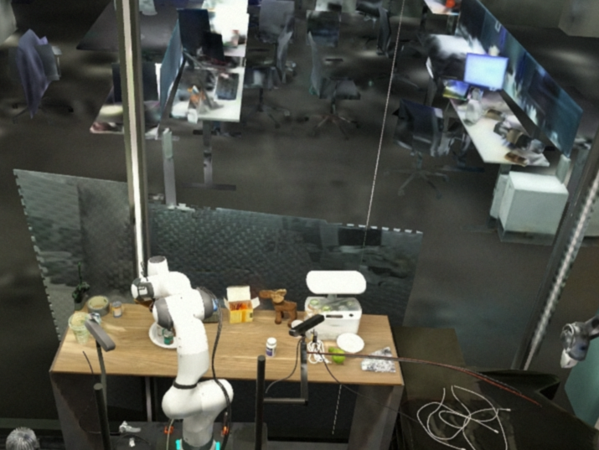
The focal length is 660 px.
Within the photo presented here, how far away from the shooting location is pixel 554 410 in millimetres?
2995

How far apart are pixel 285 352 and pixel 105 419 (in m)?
1.001

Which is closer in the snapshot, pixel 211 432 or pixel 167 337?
pixel 211 432

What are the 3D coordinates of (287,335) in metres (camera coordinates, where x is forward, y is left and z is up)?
(3.101, 0.055, -0.519)

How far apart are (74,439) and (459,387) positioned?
5.984 feet

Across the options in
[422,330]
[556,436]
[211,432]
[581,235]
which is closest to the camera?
[211,432]

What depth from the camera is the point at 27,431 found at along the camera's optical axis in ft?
10.124

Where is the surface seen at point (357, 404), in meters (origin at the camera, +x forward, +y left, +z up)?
(3.282, -0.286, -0.890)

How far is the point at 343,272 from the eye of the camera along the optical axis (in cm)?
302.2

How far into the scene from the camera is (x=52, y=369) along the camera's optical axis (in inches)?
111.28

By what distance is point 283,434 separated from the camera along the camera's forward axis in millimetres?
3861

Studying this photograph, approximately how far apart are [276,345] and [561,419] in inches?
51.79

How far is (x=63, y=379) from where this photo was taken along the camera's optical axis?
2.910 m

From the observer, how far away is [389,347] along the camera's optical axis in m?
3.085

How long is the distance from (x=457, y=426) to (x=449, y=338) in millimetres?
551

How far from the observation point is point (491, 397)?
3.019 metres

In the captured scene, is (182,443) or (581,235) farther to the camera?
(581,235)
